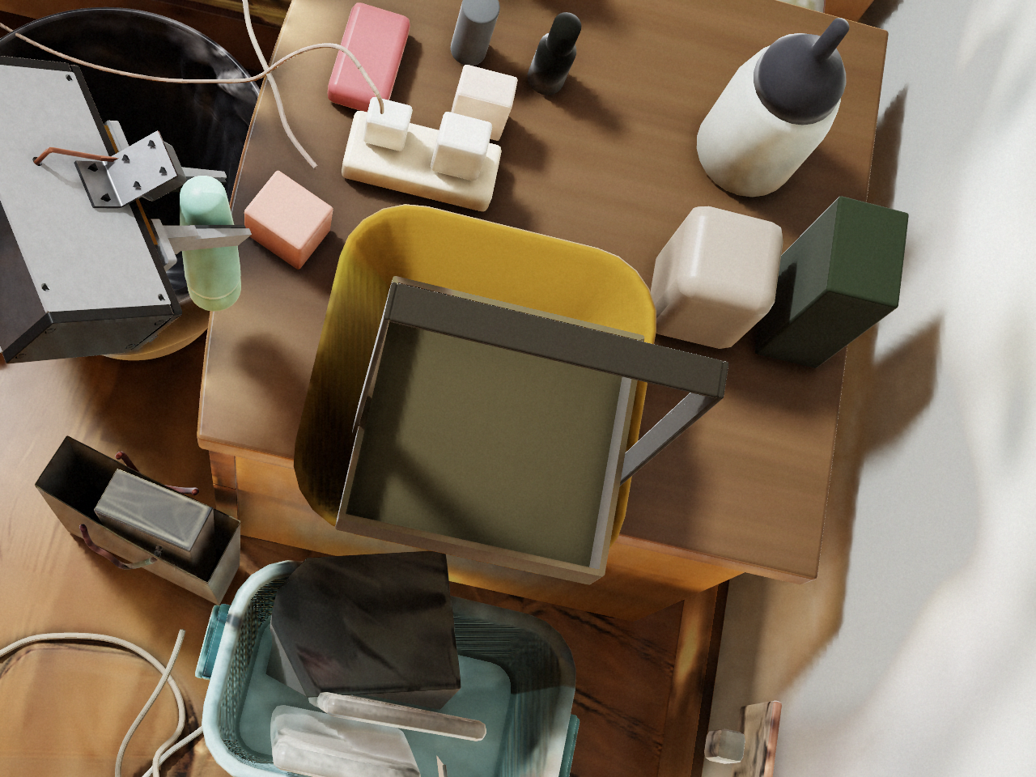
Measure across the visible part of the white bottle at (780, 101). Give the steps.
True size ≈ 7.8 cm
Edges: (736, 71), (827, 133)
Size in pixels = √((827 − 736)² + (133 − 71)²) = 110 px
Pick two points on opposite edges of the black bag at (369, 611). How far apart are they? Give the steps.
True size ≈ 12.1 cm
Edges: (362, 695), (374, 553)
Size in pixels = √((374 − 362)² + (695 − 553)²) = 143 px
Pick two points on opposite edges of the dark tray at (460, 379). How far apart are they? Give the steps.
True size ≈ 18.0 cm
Edges: (359, 401), (640, 468)
Size in pixels = √((640 − 359)² + (468 − 401)²) = 289 px
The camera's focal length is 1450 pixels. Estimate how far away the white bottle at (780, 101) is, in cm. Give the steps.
Distance from the camera = focal length × true size ÷ size in pixels = 1450 × 7.8 ÷ 110 = 102.8 cm
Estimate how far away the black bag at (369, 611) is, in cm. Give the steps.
Distance from the camera = focal length × true size ÷ size in pixels = 1450 × 12.1 ÷ 143 = 122.7 cm
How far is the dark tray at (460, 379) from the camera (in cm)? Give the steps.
Distance from the camera = focal length × true size ÷ size in pixels = 1450 × 18.0 ÷ 289 = 90.3 cm
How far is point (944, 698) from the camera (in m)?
0.90
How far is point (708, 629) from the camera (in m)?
1.39
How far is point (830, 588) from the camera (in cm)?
113.3
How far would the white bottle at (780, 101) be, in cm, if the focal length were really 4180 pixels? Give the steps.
Distance from the camera = focal length × true size ÷ size in pixels = 4180 × 7.8 ÷ 110 = 296.4 cm
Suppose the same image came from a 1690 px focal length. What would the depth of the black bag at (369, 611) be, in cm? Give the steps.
Distance from the camera = focal length × true size ÷ size in pixels = 1690 × 12.1 ÷ 143 = 143.0 cm
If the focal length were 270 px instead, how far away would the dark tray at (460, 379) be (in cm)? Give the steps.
Distance from the camera = focal length × true size ÷ size in pixels = 270 × 18.0 ÷ 289 = 16.8 cm
